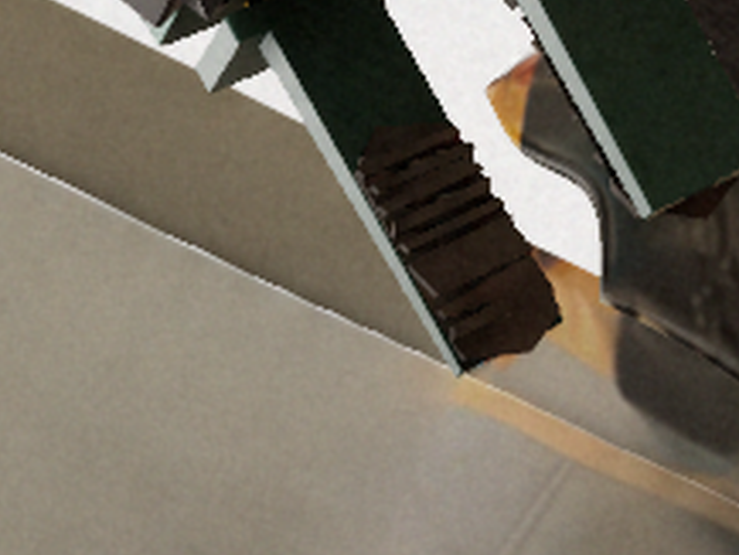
distance camera to the surface at [195, 175] (millimeters): 1206
the surface at [267, 8] z-depth (millimeters): 471
the surface at [519, 549] observed depth (millimeters): 1110
the surface at [192, 294] depth (from camera) (millimeters): 1152
distance from camera to the surface at [212, 321] (millimeters): 1145
the surface at [410, 410] depth estimate (millimeters): 1145
